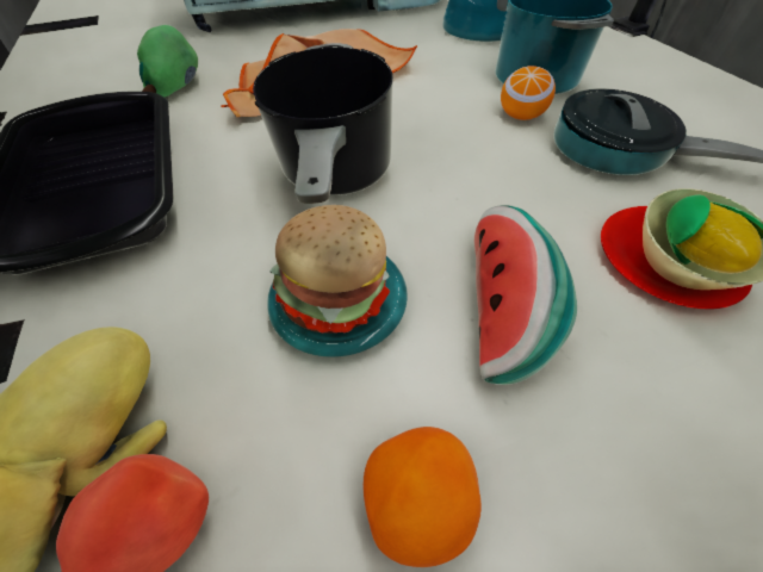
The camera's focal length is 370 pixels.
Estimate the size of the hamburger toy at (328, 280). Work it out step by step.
Real span ≈ 7.8 cm
Opposite edges: (323, 205), (333, 332)
Span in pixels = √((333 - 323)² + (332 - 205)²) = 127 px
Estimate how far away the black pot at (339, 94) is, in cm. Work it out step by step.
Real span ≈ 13.8 cm
Opposite edges: (311, 46), (354, 192)
Span in pixels = √((354 - 311)² + (192 - 46)²) = 152 px
Depth = focal length × real span / span in pixels = 370 × 13.8 / 152 = 33.6 cm
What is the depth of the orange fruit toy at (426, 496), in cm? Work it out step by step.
Real span ≈ 5.1 cm
Opposite edges: (366, 508), (479, 486)
Span in pixels = √((479 - 366)² + (508 - 486)²) = 115 px
Depth = focal length × real span / span in pixels = 370 × 5.1 / 115 = 16.4 cm
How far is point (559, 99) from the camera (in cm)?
45.2
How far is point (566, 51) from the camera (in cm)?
41.5
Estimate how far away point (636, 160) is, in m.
0.34
